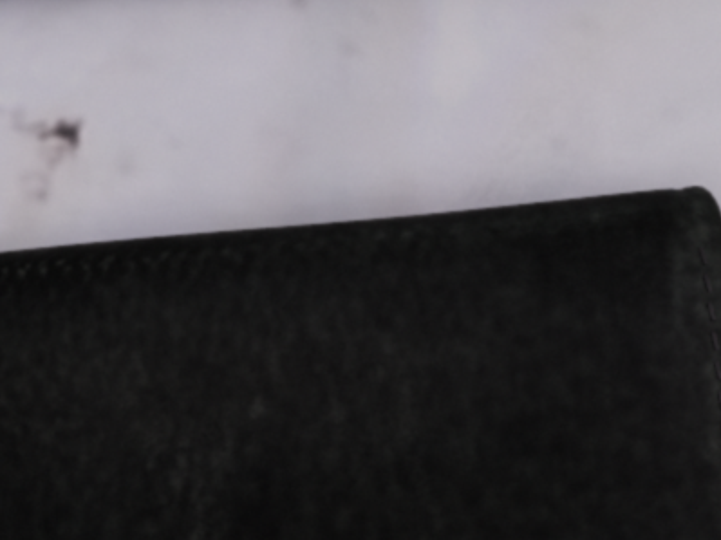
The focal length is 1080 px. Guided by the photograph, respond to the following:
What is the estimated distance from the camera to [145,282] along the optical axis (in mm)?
123

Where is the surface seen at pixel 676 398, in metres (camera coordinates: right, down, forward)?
(0.032, 0.013, 0.111)

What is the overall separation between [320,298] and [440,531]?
0.093 feet

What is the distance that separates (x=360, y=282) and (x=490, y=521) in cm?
2.9

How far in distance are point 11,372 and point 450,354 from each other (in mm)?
50

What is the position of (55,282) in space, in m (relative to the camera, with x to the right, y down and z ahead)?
(-0.036, 0.002, 0.125)

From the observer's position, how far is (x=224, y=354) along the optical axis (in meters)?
0.120

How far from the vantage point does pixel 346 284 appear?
120 millimetres

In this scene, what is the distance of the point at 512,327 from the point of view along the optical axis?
11.6 centimetres

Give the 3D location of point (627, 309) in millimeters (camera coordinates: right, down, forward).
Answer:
(27, 4, 114)

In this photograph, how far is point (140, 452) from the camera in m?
0.119

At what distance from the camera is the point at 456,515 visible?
111mm

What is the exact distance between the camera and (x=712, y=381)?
112 mm

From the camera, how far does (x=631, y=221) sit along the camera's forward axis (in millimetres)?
118

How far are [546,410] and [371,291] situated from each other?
23mm

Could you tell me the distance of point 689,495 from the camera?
0.109 meters

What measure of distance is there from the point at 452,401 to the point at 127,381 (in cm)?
3.7
